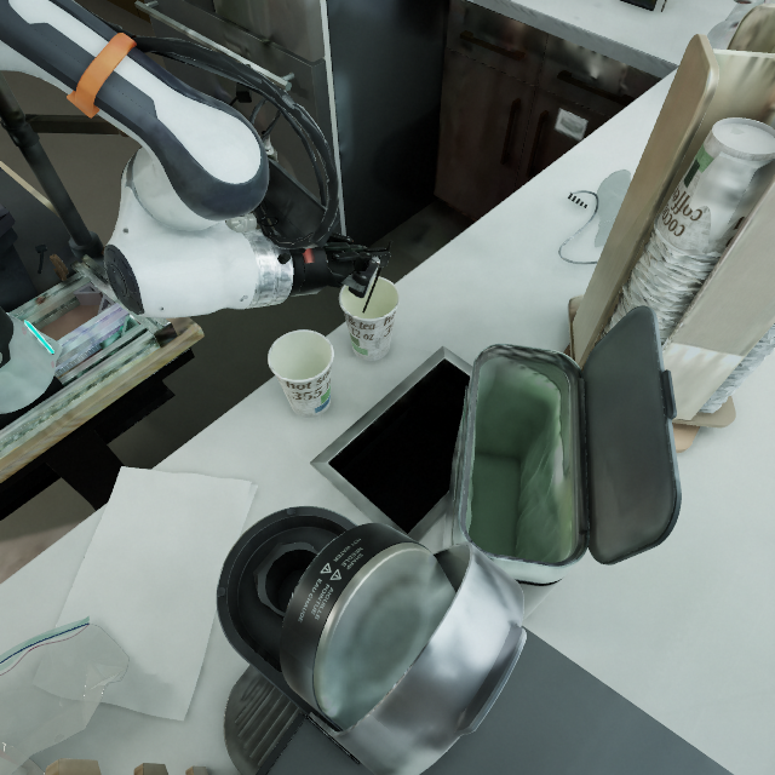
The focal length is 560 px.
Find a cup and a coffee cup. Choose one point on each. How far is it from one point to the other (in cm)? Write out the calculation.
Cup: at (759, 144), depth ≈ 51.4 cm
Coffee cup: at (310, 383), depth ≈ 74.5 cm
Offset across the image ≈ 49.1 cm
Depth offset = 74.5 - 51.4 = 23.1 cm
Straight-line distance = sqrt(offset across the image^2 + depth offset^2) = sqrt(49.1^2 + 23.1^2) = 54.3 cm
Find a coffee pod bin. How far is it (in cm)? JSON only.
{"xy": [603, 471], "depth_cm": 51.5}
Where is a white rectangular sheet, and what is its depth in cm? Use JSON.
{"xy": [141, 600], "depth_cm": 68.4}
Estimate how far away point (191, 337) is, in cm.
107.5
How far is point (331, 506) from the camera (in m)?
0.753
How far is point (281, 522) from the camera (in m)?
0.439
